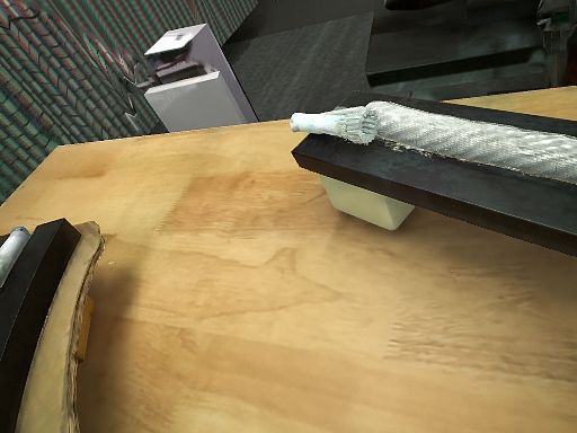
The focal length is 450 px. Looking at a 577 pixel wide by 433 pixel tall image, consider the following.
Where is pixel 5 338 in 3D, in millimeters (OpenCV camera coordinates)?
(-156, 67, 248)

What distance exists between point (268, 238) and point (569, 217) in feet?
0.640

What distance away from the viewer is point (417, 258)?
10.47 inches

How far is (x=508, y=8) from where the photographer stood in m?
0.383

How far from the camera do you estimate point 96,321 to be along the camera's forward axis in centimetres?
33.6

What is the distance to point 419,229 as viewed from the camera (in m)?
0.280

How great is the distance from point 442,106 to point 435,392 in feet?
0.507

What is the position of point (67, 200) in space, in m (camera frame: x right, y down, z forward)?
(-0.241, -0.018, 0.490)

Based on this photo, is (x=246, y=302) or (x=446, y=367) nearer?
(x=446, y=367)

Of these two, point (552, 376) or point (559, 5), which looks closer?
point (552, 376)

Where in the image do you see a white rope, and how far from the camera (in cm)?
[496,150], 20.4 cm

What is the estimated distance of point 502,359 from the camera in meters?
0.210

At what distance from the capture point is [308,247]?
1.003ft

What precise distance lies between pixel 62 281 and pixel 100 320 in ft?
0.160

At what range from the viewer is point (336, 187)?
291 mm

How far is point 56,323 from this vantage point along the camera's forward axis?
0.274m

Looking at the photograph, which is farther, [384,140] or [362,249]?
[362,249]

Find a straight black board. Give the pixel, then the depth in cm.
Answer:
[393, 170], 23.5 cm

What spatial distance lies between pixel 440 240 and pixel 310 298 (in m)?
0.085
